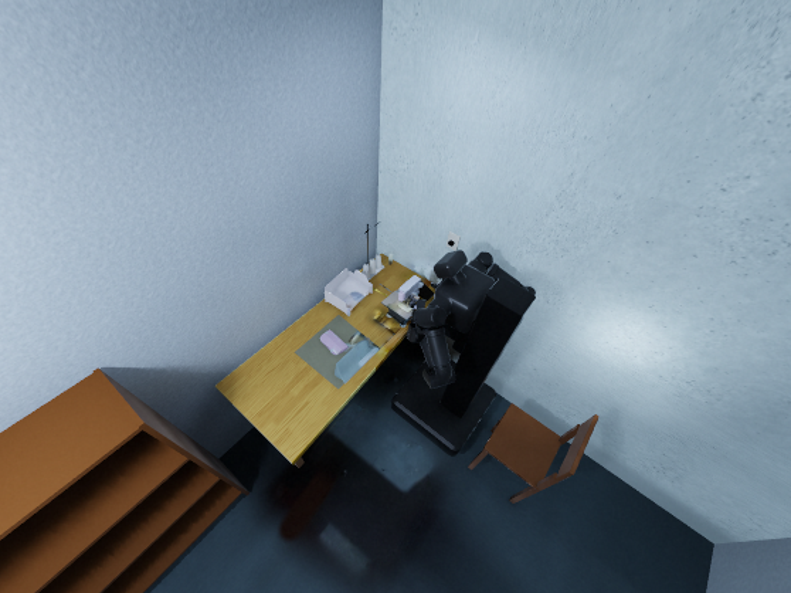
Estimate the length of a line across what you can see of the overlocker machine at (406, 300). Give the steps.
True size ~ 28.6 cm
Edges: (390, 317), (423, 284)
Size in the image = sqrt((423 - 390)**2 + (317 - 284)**2) = 47 px
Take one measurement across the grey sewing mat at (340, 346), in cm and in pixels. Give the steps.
True size ~ 33.6 cm
Edges: (316, 371), (357, 330)
Size in the image = sqrt((357 - 316)**2 + (371 - 330)**2) = 58 px
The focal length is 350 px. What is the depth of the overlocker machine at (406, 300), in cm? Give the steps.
Depth = focal length * true size / size in the image = 350 * 28.6 / 47 = 213.0 cm
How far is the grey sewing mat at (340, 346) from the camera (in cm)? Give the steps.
Depth = focal length * true size / size in the image = 350 * 33.6 / 58 = 202.8 cm
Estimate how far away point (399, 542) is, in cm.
210.7
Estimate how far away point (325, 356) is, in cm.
193.8
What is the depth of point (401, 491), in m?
2.277
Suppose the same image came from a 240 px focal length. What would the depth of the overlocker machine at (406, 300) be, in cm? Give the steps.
Depth = focal length * true size / size in the image = 240 * 28.6 / 47 = 146.0 cm
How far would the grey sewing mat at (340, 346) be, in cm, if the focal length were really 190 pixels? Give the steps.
Depth = focal length * true size / size in the image = 190 * 33.6 / 58 = 110.1 cm
